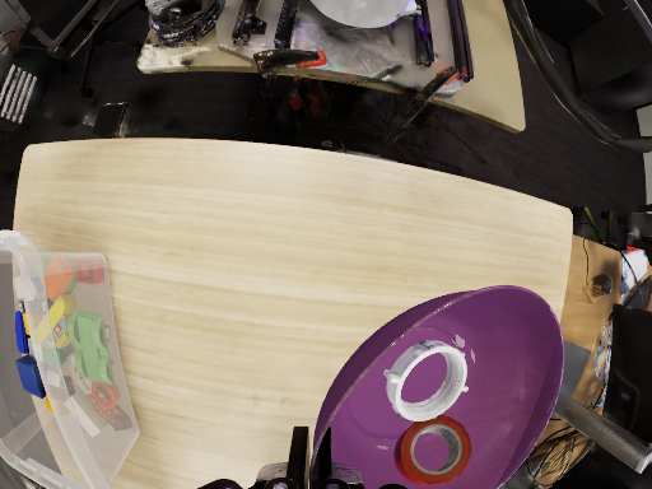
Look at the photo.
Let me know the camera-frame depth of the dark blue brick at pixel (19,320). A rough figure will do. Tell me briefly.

23 cm, roughly.

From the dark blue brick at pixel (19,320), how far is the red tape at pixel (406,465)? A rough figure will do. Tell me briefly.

approx 51 cm

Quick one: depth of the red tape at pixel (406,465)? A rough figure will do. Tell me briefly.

Looks like 13 cm.

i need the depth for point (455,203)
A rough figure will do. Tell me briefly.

Looks like 32 cm.

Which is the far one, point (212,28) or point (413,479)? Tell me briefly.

Point (212,28) is more distant.

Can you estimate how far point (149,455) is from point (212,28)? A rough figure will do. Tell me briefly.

67 cm

